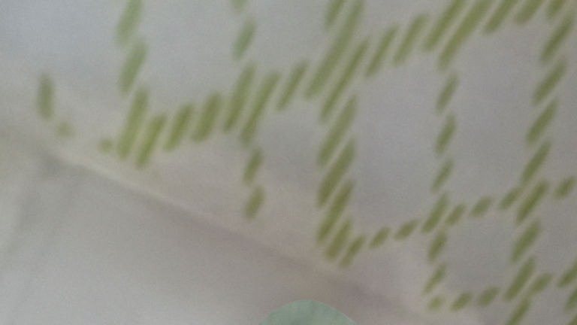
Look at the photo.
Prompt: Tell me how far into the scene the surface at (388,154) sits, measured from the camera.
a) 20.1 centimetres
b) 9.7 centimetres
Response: b

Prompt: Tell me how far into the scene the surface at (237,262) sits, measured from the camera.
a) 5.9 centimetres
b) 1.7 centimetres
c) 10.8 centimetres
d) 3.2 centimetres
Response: c

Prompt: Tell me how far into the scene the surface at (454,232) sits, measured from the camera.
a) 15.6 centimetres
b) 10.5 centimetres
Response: b

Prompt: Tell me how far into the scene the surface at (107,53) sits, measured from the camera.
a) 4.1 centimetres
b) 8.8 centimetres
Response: b

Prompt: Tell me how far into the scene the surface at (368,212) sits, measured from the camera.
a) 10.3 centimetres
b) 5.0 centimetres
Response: a

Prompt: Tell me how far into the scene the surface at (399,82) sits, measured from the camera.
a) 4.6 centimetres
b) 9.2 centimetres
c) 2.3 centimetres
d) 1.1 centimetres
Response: b

